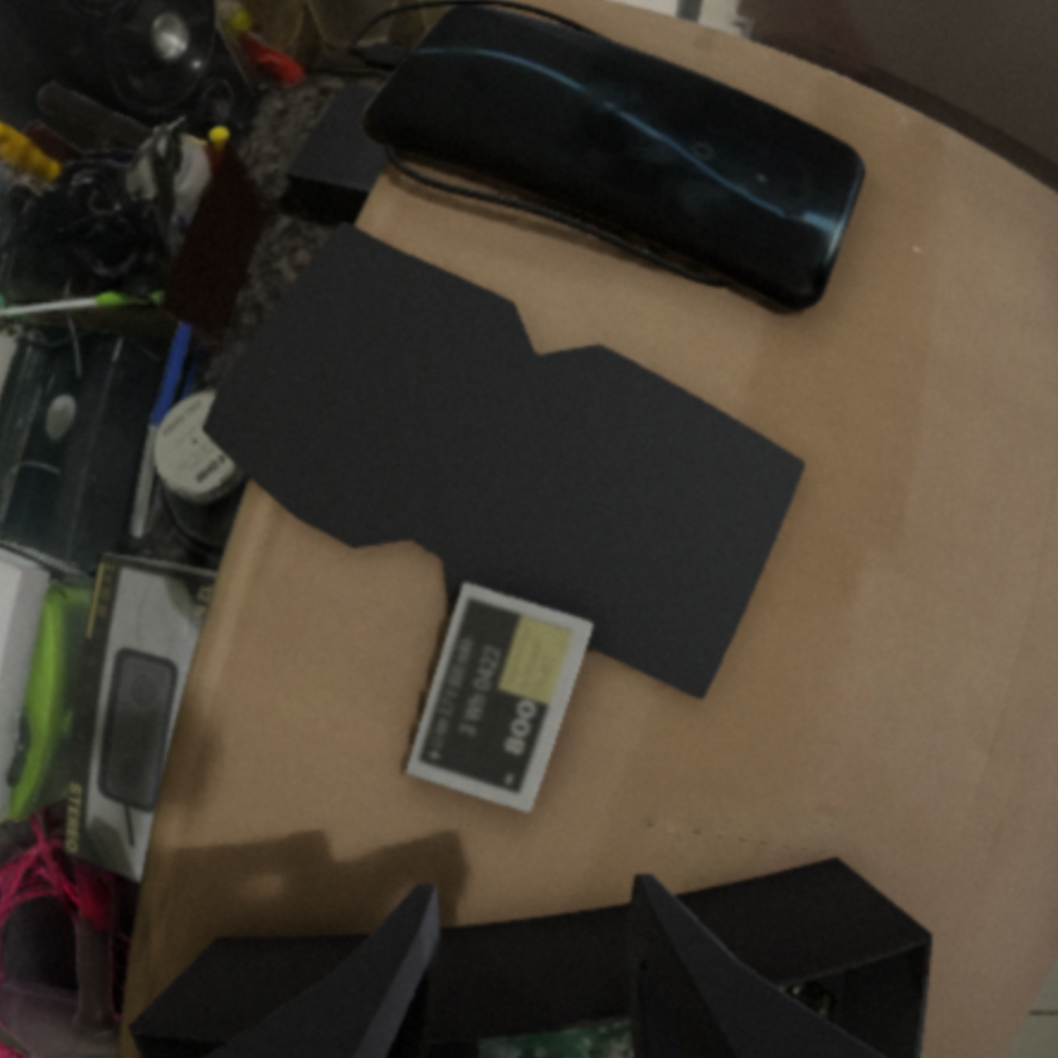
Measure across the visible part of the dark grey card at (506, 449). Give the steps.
Actual span: about 6.7 cm
Edges: (443, 579), (555, 350)
Span in pixels = sqrt((555 - 443)^2 + (579 - 350)^2) = 255 px
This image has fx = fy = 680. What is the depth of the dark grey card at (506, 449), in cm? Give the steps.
Depth = focal length * actual span / span in pixels = 680 * 6.7 / 255 = 17.9 cm
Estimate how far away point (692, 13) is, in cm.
56.4
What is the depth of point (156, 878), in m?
0.176
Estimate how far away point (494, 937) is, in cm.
16.1
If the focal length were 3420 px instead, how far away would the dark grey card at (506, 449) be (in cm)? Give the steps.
Depth = focal length * actual span / span in pixels = 3420 * 6.7 / 255 = 89.9 cm
